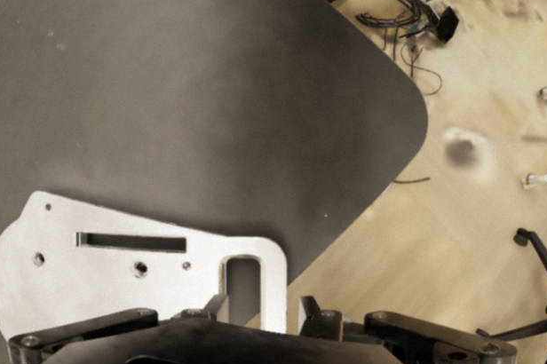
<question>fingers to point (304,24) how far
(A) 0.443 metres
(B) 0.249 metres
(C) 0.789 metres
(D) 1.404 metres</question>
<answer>(B)</answer>
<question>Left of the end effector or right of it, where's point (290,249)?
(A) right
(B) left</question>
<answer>(A)</answer>
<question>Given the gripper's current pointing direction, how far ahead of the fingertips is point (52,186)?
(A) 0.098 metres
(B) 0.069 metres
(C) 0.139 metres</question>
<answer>(A)</answer>
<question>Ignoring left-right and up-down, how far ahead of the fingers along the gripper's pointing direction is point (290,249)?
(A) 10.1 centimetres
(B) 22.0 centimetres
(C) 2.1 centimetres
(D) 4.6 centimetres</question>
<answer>(A)</answer>
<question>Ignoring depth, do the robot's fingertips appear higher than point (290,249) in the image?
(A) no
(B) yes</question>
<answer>(A)</answer>
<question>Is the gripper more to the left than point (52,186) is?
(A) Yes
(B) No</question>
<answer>(B)</answer>
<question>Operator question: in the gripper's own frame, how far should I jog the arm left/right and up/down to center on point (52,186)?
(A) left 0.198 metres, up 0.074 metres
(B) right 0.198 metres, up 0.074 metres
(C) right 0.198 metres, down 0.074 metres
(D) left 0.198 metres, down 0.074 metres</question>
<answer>(A)</answer>
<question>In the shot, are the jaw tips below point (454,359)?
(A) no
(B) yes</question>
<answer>(A)</answer>
